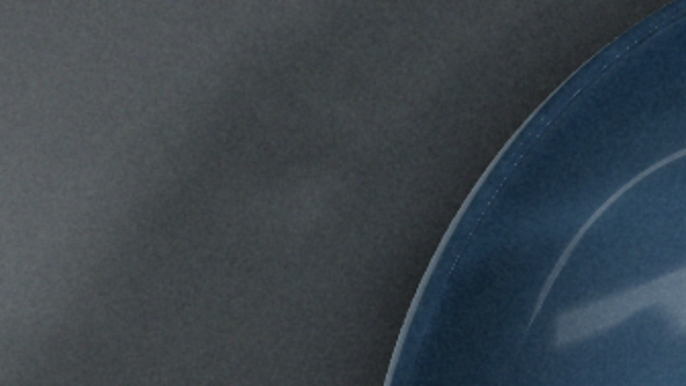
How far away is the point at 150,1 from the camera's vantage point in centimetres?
17.4

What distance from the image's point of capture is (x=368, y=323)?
0.635 feet

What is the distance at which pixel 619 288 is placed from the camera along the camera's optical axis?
19.6cm

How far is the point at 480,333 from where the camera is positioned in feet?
0.602

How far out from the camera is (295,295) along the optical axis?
7.41 inches

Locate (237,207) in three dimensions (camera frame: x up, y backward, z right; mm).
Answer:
(-3, -183, -19)

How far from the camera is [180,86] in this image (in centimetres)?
17.7

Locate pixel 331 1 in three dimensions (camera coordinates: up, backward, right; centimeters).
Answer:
(3.5, -18.3, -0.2)

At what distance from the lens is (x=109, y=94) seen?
0.174 metres

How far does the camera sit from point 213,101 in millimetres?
179

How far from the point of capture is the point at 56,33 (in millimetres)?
170
